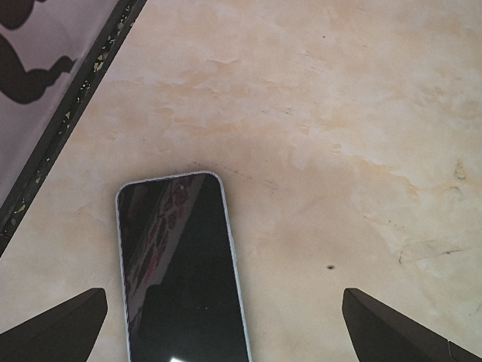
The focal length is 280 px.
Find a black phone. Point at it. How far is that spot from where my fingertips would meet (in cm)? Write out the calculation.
Where the fingertips would meet: pixel (224, 300), depth: about 10.4 cm
Black phone: pixel (206, 361), depth: about 17.2 cm
Forward = object depth - fingertip depth = 17.2 - 10.4 = 6.8 cm
Right of the fingertips: about -1.4 cm
Down from the fingertips: about 6.0 cm
Straight-line distance = sqrt(forward^2 + right^2 + down^2) = sqrt(6.8^2 + (-1.4)^2 + 6.0^2) = 9.2 cm
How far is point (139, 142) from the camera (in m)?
0.216
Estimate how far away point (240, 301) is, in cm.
17.9
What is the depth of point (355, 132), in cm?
22.2
